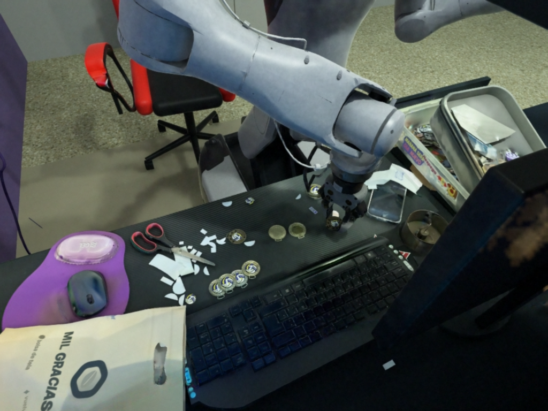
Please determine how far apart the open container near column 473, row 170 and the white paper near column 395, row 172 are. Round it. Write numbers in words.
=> sixteen centimetres
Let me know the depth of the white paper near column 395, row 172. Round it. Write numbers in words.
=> eighty centimetres
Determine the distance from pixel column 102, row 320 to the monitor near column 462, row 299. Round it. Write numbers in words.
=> fifty-four centimetres
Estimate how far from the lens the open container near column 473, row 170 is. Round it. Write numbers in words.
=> sixty-nine centimetres
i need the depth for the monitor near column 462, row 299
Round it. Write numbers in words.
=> thirty-seven centimetres
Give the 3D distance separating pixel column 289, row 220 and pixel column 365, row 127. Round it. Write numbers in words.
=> thirty-one centimetres
